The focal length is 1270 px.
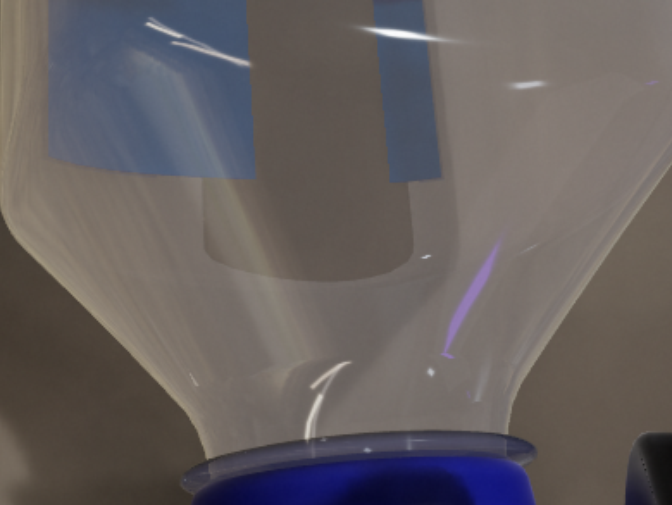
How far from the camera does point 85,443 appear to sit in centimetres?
13.9

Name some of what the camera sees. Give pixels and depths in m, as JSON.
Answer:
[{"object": "clear bottle", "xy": [438, 59], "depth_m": 0.094}]

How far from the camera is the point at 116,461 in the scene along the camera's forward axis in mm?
139

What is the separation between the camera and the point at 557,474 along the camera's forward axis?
0.151 meters

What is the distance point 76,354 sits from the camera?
0.141 m

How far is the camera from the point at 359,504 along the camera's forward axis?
0.323ft

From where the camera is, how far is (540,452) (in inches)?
5.97

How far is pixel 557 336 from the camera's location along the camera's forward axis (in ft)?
0.514

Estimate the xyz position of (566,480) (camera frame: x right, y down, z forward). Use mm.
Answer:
(27, 27, 151)

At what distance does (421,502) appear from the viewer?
0.099 meters
